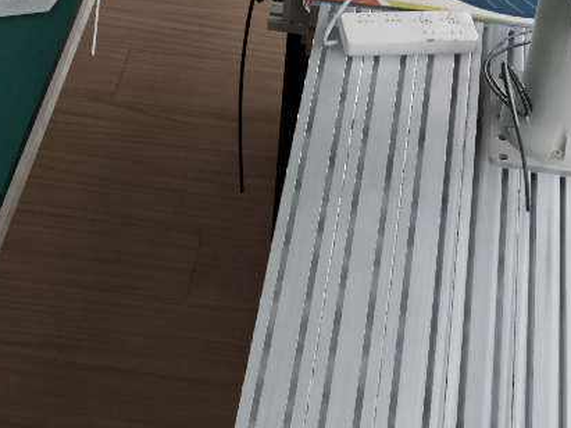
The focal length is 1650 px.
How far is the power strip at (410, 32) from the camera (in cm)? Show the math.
Physical size ≈ 20.7 cm
Edge pixels: (340, 34), (476, 31)
Apparent size = sqrt((476 - 340)^2 + (34 - 31)^2) = 136 px
Depth = focal length * physical size / apparent size = 1650 * 20.7 / 136 = 251.1 cm
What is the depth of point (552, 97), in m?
2.239
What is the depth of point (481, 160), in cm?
229.2
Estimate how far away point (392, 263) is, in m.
2.121
